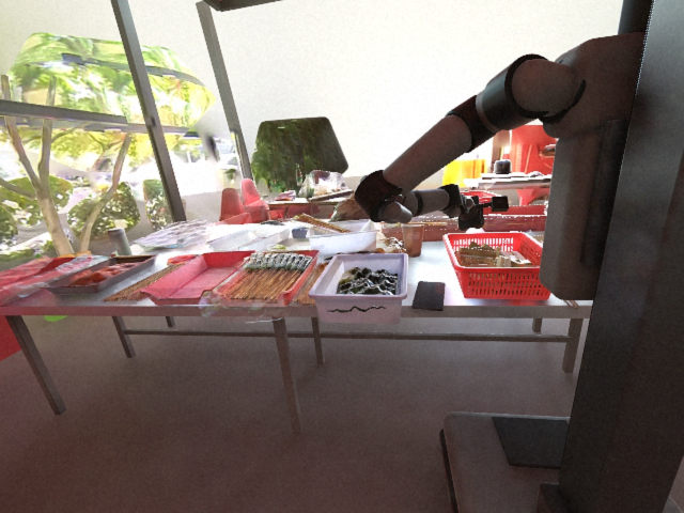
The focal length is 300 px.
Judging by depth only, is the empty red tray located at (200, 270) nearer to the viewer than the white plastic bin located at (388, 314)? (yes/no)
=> No
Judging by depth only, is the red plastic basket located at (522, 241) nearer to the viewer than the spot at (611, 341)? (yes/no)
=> No
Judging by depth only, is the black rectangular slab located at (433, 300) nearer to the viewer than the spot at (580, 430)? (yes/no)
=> No
